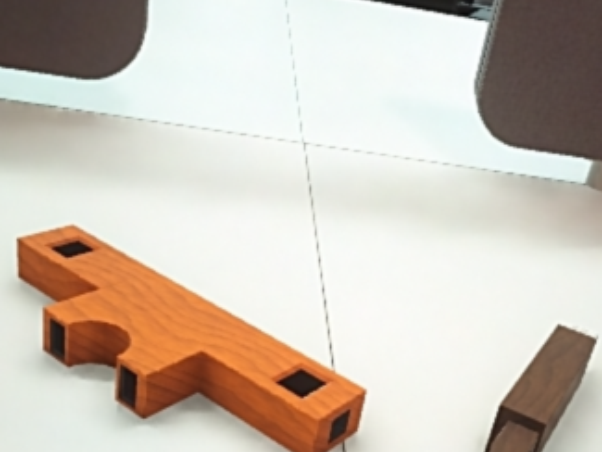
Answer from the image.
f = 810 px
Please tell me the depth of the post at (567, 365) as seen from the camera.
26.2 cm
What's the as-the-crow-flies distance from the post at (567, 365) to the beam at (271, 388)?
10.2 cm
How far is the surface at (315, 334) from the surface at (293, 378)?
5.3 cm
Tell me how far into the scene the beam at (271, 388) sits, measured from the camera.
23.3 cm
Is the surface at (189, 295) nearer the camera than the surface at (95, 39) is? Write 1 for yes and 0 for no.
1
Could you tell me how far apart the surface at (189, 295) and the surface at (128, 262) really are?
3.0 cm
